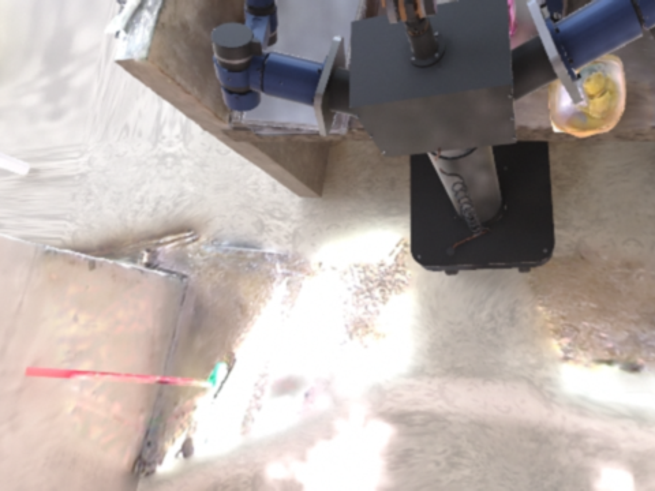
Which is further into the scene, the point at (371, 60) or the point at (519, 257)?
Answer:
The point at (519, 257)
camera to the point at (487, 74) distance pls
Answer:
2.7 ft
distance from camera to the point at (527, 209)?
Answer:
5.4 ft
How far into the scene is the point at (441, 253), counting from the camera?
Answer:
5.7 ft
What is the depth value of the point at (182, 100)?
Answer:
5.1 ft
